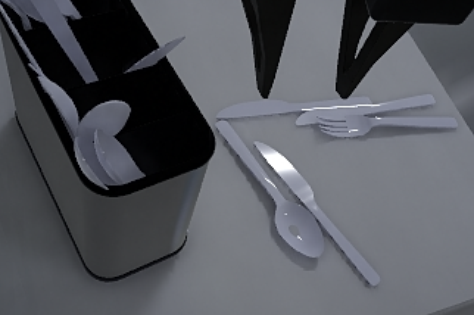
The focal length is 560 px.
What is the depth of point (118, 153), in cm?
32.4
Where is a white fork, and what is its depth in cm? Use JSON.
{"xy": [361, 125], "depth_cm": 53.0}
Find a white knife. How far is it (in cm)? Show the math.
Position in the image: (278, 165)
Endpoints: (263, 143), (378, 282)
Apparent size = sqrt((378 - 263)^2 + (282 - 143)^2) = 180 px
Real size ≈ 15.4 cm
Distance = focal length * real size / apparent size = 560 * 15.4 / 180 = 47.9 cm
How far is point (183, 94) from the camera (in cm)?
33.9
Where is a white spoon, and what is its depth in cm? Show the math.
Position in the image: (108, 122)
Endpoints: (76, 128), (129, 113)
Apparent size = sqrt((129 - 76)^2 + (128 - 113)^2) = 55 px
Real size ≈ 3.0 cm
Distance = focal length * real size / apparent size = 560 * 3.0 / 55 = 30.5 cm
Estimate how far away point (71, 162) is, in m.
0.301
